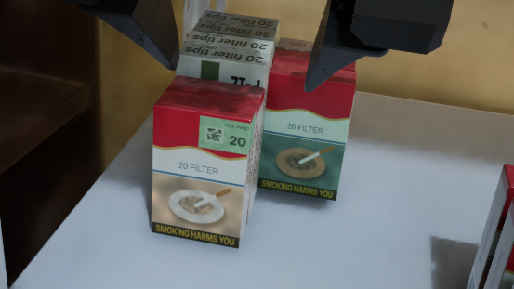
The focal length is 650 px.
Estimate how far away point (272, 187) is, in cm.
45.0
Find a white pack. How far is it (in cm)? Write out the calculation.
Location: (257, 45)
Endpoints: (192, 31), (273, 55)
Apparent size = √((273 − 192)² + (55 − 31)²) = 84 px
Physical size ≈ 5.8 cm
Depth = focal length × physical size / apparent size = 650 × 5.8 / 84 = 44.9 cm
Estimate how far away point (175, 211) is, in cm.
38.8
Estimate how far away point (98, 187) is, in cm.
44.0
